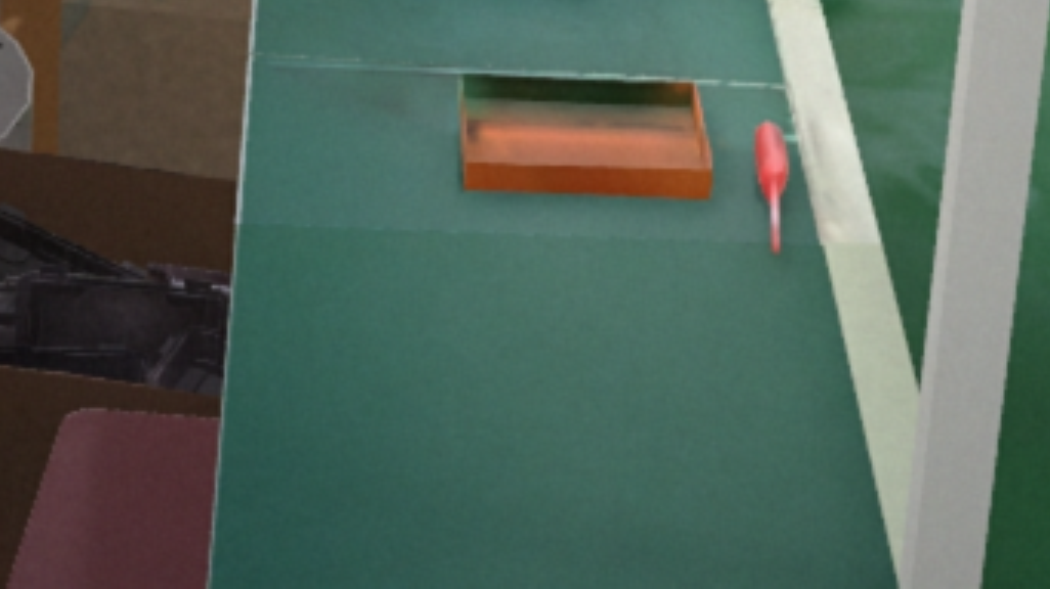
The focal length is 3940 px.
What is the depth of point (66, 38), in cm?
383.1
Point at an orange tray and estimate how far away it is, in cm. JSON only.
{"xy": [633, 151], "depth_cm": 281.0}
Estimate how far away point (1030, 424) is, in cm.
249.1
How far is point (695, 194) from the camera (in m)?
2.749
